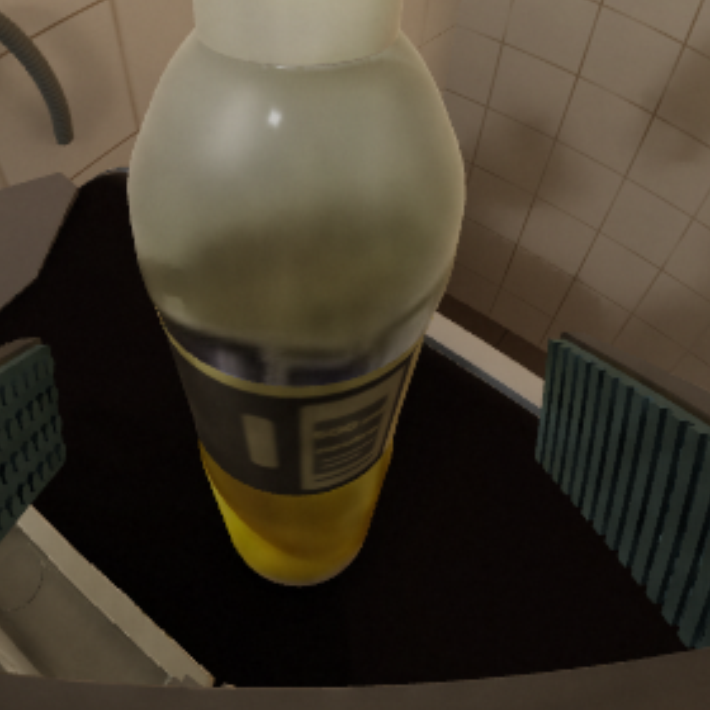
Q1. Say how far the yellow detergent bottle at (315, 224) is from pixel (592, 257).
A1. 1.315 m

Q2. What's the z-distance of the yellow detergent bottle at (315, 224) from the camera?
A2. 0.081 m

Q3. Seen from the camera, which is farther off, pixel (470, 551) or pixel (401, 300)?
A3. Pixel (470, 551)

Q4. Compute the norm of the vector from pixel (366, 26) to pixel (480, 295).
A4. 1.538 m

Q5. What's the length of the vector from pixel (401, 300) to pixel (343, 143)?
A5. 0.028 m

Q6. Camera distance of pixel (480, 295)?
A6. 1.569 m

